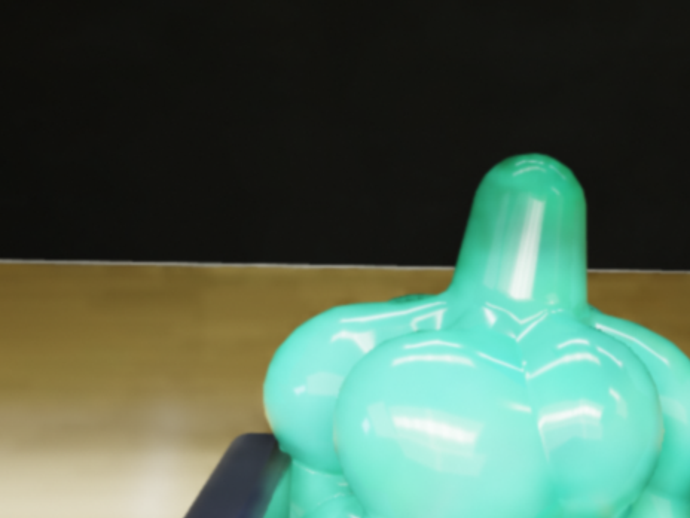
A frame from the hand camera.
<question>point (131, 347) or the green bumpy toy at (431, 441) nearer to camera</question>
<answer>the green bumpy toy at (431, 441)</answer>
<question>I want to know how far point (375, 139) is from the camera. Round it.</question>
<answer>20cm</answer>
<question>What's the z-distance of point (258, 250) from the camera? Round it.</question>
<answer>22cm</answer>
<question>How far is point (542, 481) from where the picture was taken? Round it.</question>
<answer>9cm</answer>
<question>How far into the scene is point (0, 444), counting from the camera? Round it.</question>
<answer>19cm</answer>
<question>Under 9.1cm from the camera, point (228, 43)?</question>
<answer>no</answer>
